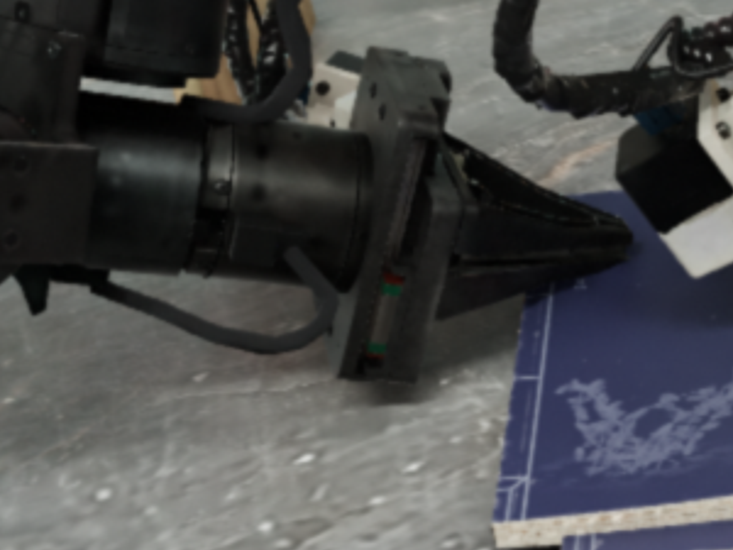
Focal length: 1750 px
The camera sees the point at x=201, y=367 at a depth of 0.67 m.
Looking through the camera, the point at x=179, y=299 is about 0.72 m away.
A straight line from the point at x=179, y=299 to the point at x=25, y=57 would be 0.19 m long.
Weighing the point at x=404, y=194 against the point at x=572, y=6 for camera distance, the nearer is the point at x=404, y=194.
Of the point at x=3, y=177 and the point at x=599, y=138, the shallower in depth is the point at x=3, y=177.
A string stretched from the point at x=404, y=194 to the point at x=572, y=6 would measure 0.33 m.
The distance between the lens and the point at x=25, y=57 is 0.55 m.
